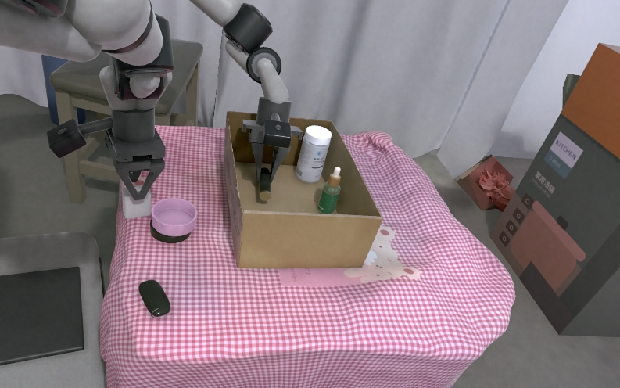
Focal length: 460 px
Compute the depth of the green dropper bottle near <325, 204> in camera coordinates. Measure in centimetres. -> 82.0
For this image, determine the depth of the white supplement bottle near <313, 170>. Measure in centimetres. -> 88.7
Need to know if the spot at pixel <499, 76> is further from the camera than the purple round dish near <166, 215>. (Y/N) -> Y
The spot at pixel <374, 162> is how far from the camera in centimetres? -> 102.8
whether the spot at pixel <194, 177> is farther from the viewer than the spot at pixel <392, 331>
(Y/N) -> Y
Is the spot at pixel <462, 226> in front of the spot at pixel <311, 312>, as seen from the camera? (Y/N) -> N
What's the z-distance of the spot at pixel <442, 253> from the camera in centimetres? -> 80.2
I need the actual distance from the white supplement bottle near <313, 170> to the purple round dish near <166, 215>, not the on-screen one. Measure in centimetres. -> 29.5
